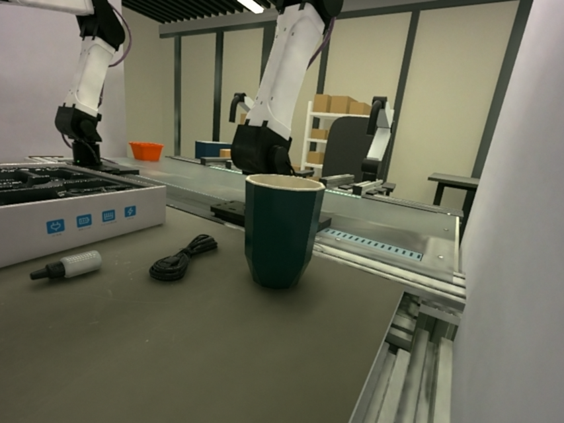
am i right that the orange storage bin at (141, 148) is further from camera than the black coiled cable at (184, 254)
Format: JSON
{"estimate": true}
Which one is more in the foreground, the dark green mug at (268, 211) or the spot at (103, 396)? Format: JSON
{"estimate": "spot at (103, 396)"}
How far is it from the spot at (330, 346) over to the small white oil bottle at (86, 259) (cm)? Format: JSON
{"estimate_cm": 25.2}
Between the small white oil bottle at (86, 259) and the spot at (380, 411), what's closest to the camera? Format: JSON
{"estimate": "spot at (380, 411)"}
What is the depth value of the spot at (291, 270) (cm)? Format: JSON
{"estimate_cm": 28.4}
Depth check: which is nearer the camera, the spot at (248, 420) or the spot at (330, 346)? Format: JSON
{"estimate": "spot at (248, 420)"}
